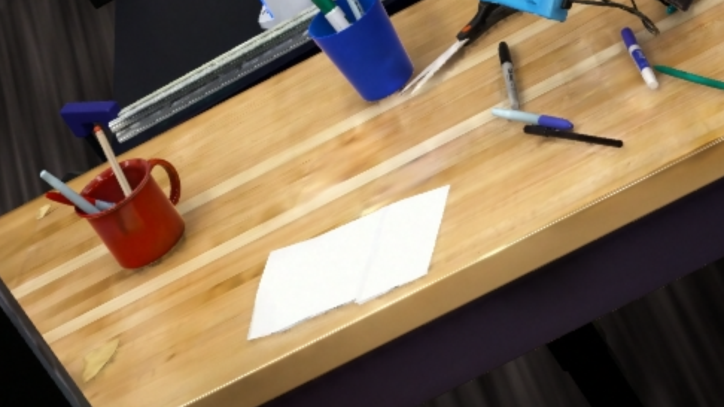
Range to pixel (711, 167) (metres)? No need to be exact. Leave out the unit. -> 4.2
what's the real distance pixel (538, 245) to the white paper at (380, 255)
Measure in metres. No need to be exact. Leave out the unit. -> 0.2
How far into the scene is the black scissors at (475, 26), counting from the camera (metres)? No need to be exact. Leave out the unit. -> 4.6
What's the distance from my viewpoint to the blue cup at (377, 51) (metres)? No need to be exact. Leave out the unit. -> 4.6
